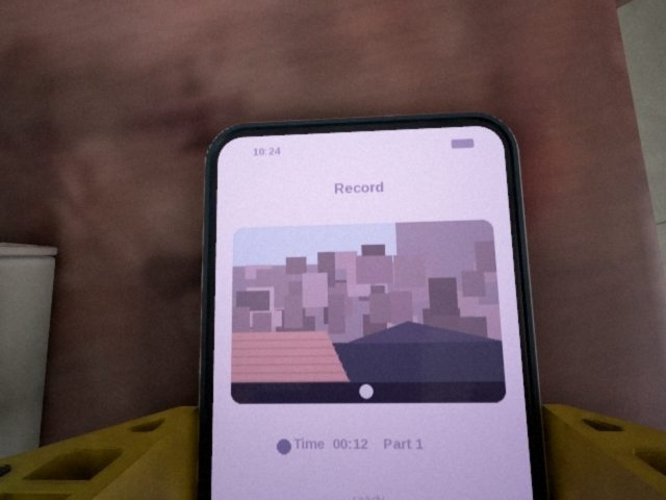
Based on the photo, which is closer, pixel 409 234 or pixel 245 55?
pixel 409 234

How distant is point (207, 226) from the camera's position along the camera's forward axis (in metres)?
0.091

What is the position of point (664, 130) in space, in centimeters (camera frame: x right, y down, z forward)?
(73.6, -26.4, 85.3)

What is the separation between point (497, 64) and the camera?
0.106m

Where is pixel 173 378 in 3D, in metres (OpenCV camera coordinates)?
(-0.046, 0.037, 0.110)

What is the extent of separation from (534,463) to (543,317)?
0.039m

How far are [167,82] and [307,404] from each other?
0.097m

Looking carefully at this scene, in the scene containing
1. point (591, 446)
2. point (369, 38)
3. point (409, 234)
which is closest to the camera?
point (591, 446)

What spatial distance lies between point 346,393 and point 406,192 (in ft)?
0.156

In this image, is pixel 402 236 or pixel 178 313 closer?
pixel 402 236

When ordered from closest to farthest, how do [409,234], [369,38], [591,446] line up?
[591,446] → [409,234] → [369,38]

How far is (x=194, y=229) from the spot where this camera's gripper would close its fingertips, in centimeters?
7.0

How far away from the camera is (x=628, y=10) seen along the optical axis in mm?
860

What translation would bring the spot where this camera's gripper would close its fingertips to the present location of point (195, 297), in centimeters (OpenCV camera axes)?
(-4.7, -2.7, 2.0)

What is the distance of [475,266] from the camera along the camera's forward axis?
86mm

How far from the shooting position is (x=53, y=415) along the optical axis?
112 mm

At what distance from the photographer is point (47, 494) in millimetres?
57

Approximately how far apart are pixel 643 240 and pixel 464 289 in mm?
58

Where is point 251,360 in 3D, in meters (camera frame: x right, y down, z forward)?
(-0.018, 0.025, 0.087)

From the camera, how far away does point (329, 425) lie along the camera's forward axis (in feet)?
0.275

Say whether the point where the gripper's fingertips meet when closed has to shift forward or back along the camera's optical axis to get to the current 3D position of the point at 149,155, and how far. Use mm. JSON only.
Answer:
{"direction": "forward", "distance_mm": 21}

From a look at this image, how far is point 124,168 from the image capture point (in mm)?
112

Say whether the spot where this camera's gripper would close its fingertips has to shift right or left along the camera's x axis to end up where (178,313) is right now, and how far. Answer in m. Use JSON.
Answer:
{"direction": "left", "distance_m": 0.052}

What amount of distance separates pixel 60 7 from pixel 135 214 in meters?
0.065

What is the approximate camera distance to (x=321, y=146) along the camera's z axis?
9.2cm

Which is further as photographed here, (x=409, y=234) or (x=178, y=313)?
(x=178, y=313)

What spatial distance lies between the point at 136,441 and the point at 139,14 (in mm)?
114
